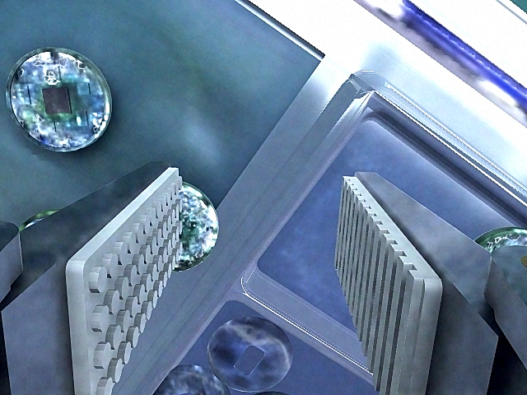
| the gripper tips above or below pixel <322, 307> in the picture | above |
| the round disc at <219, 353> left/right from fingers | left by 0.014 m |
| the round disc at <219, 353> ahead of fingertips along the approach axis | 0.028 m |
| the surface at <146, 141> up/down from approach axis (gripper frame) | up by 0.013 m |
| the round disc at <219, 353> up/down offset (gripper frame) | down by 0.055 m |
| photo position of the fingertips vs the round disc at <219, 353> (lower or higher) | higher |
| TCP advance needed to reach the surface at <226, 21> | 0.034 m |
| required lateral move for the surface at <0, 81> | left |
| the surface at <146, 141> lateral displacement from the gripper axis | left by 0.034 m |
